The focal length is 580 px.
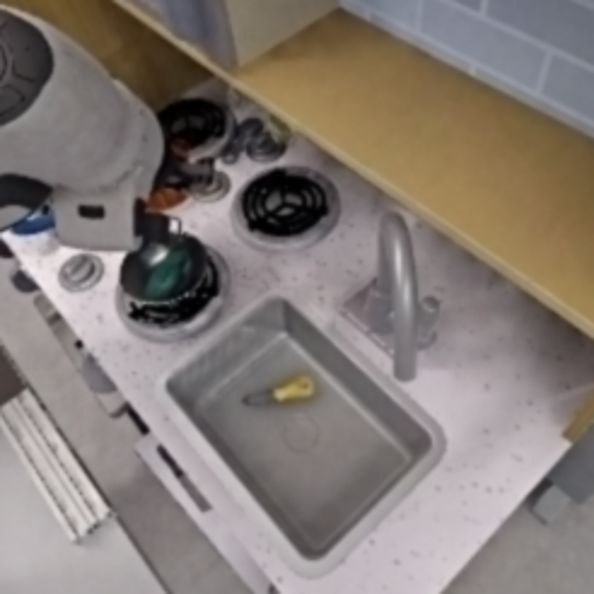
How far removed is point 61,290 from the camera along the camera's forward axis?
683 millimetres

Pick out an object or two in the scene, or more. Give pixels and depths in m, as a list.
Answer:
- tap spout (394,276): 0.405 m

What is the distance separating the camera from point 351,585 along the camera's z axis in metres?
0.484

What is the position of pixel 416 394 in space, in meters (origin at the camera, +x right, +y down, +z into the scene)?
(0.118, 0.097, 0.568)

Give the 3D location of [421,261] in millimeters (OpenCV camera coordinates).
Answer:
(141, -39, 652)

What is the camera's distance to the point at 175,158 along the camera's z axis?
0.527 meters

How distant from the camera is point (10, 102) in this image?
1.012 feet

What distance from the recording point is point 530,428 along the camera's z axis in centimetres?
53.8

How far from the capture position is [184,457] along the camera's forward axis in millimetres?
558

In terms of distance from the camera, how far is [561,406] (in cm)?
54.6

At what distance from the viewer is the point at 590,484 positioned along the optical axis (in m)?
0.943
